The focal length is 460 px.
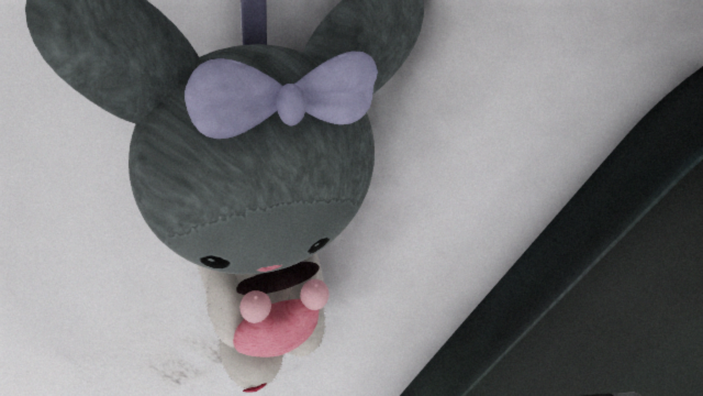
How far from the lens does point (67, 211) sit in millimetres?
179

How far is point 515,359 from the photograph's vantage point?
0.17 meters

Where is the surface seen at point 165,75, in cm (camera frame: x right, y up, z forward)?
(-3.9, 2.6, 9.7)

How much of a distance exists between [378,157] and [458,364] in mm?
78

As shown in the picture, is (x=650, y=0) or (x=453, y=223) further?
(x=453, y=223)

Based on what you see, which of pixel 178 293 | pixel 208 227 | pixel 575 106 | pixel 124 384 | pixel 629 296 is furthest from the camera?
pixel 124 384

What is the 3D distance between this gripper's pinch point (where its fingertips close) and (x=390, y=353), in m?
0.10

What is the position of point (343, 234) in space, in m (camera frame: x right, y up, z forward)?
(-0.003, -0.013, 0.165)

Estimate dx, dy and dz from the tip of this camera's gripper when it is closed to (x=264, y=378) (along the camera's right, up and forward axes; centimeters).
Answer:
(-2.7, -1.2, 6.1)

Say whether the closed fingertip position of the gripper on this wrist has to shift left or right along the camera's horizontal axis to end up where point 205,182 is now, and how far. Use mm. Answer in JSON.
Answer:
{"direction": "left", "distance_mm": 30}

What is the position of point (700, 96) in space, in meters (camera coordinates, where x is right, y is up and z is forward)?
(0.086, 0.025, 0.114)

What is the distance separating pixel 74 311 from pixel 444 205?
170 mm

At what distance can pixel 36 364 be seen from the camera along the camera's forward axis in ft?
0.75

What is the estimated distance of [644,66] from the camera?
0.408 ft

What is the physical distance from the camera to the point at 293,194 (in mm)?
104

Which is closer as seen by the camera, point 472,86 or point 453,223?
point 472,86

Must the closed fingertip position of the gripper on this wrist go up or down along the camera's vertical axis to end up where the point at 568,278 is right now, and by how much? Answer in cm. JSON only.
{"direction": "up", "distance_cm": 2.3}

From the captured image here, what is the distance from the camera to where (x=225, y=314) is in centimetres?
13.3

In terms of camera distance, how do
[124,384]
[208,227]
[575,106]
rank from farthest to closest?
[124,384]
[575,106]
[208,227]

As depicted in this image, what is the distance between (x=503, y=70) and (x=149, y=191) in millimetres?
98

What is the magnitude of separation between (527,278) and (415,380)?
73mm

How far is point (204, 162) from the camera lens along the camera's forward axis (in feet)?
0.32

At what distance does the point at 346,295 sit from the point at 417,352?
3.9 cm

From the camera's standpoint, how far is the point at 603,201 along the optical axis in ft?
0.42

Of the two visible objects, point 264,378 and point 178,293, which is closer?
point 264,378

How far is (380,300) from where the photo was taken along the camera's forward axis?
0.579ft
